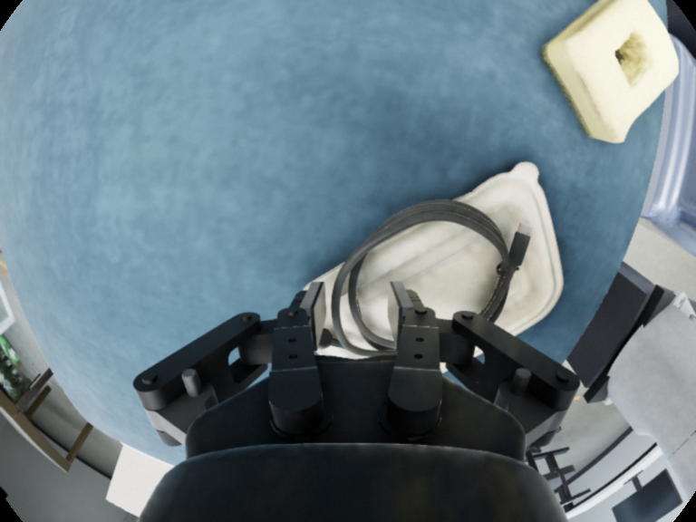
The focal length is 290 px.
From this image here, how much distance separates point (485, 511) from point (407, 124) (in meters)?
0.159

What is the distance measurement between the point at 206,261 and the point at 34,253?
0.832 ft

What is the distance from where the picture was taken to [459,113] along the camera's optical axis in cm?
13.7

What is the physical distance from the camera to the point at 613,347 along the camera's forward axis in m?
0.224

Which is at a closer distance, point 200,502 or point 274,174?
point 200,502

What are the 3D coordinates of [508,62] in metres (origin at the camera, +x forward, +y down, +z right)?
(0.120, -0.115, 0.093)

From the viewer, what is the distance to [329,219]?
16.7 cm

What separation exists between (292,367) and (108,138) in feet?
0.676

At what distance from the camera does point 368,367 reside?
0.080m

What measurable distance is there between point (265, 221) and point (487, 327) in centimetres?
13.3

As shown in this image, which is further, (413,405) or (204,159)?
(204,159)

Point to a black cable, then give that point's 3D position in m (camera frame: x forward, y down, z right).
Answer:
[462,216], at (0.139, -0.023, 0.059)

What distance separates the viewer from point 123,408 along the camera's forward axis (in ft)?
0.953

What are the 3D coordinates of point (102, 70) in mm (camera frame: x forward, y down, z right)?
(118, -135, -174)

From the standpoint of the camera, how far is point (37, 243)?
0.584 ft

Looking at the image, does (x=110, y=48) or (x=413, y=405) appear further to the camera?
(x=110, y=48)

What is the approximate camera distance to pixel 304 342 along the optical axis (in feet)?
0.273

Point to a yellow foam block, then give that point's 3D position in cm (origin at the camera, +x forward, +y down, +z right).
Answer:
(568, 57), at (9.4, -10.9, 11.9)

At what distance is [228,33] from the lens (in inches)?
4.63
